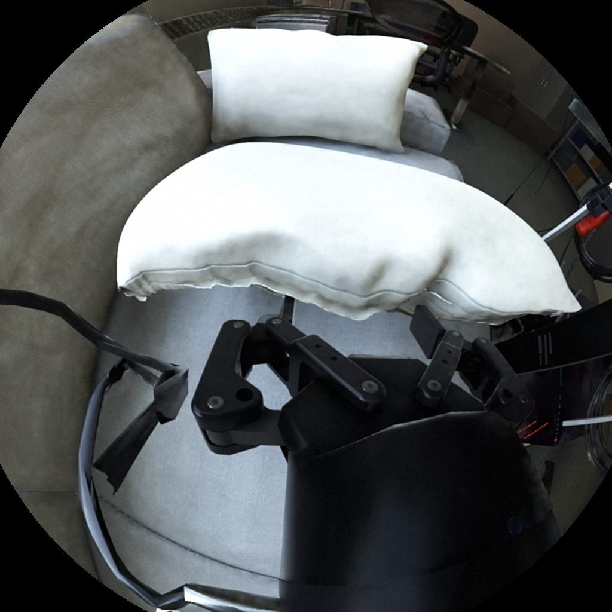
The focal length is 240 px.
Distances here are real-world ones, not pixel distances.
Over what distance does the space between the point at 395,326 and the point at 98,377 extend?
1.474 ft

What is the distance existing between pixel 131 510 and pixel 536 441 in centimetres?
93.6

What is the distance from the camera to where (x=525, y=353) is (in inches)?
12.71

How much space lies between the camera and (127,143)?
9.35 inches

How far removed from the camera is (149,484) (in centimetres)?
21.5

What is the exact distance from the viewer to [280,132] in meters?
0.392

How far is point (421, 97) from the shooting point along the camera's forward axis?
426mm

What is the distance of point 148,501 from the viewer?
0.679ft

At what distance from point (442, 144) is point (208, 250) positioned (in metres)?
0.611

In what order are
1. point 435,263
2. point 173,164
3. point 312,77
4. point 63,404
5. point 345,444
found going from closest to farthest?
point 345,444
point 435,263
point 63,404
point 312,77
point 173,164

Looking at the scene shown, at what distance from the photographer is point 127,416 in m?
0.243

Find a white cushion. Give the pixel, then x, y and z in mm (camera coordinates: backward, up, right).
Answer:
(389,244), at (-117, 33, 44)

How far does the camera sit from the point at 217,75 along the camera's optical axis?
0.285 meters

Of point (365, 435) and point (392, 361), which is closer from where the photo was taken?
point (365, 435)

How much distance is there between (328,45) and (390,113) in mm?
172

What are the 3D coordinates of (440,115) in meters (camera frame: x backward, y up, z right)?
(-0.399, 0.490, 0.344)

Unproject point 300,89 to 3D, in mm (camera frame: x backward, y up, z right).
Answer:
(-294, 378, -10)

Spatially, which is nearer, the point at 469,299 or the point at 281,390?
the point at 469,299
